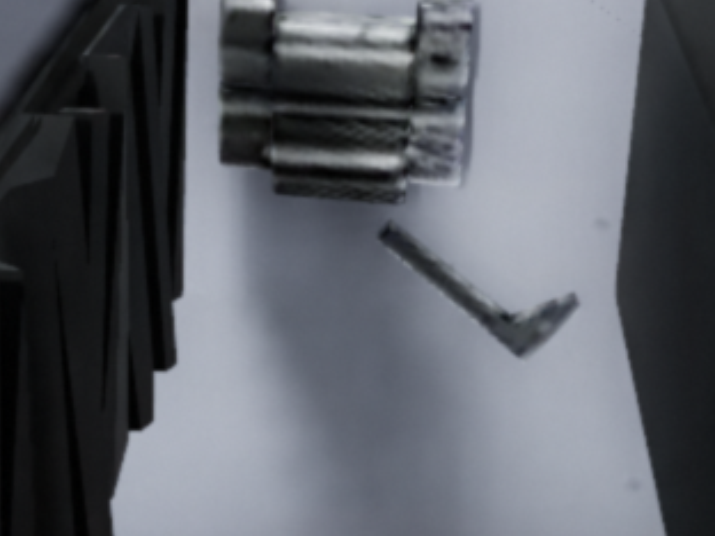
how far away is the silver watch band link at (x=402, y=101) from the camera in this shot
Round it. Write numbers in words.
eleven centimetres
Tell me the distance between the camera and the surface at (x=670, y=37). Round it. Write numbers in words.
seven centimetres
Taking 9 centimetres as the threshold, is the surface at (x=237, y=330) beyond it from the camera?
yep
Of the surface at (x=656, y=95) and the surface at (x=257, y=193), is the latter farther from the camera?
yep
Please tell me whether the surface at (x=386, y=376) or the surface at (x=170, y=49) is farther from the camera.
the surface at (x=386, y=376)
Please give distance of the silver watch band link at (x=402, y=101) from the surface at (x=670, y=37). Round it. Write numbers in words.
four centimetres
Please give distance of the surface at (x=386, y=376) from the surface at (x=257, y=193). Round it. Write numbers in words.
two centimetres
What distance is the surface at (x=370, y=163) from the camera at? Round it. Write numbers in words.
twelve centimetres
